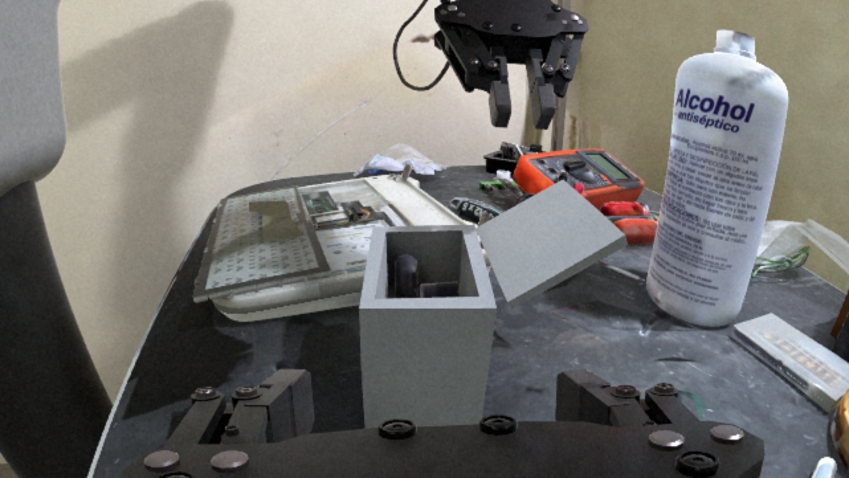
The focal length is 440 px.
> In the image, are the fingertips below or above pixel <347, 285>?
Below.
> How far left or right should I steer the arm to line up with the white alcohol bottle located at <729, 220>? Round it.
8 inches to the right.
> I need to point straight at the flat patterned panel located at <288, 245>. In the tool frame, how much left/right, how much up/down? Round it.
4 inches to the left, 2 inches up.
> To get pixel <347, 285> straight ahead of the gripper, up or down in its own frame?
Up.
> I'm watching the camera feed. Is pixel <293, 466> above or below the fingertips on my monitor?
Below.
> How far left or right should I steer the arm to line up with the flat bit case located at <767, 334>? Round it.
10 inches to the right.
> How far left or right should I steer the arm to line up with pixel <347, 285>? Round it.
2 inches to the left.
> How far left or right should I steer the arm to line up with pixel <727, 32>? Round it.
8 inches to the right.
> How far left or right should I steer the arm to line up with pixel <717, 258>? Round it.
8 inches to the right.
